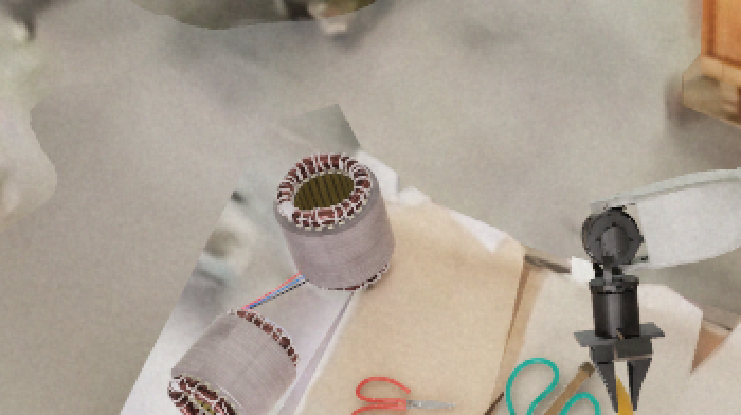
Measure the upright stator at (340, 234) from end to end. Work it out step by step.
Actual span ≈ 21.7 cm
Edge pixels: (309, 155), (362, 287)
Span in the image = √((362 − 309)² + (287 − 155)²) = 142 px
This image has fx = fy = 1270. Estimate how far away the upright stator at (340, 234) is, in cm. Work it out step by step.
Depth = focal length × actual span / span in the image = 1270 × 21.7 / 142 = 194.1 cm
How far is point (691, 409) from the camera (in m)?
1.775
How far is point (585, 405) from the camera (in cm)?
180.6
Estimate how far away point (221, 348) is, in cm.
176.4
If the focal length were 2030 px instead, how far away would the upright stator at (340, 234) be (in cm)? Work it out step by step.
Depth = focal length × actual span / span in the image = 2030 × 21.7 / 142 = 310.2 cm
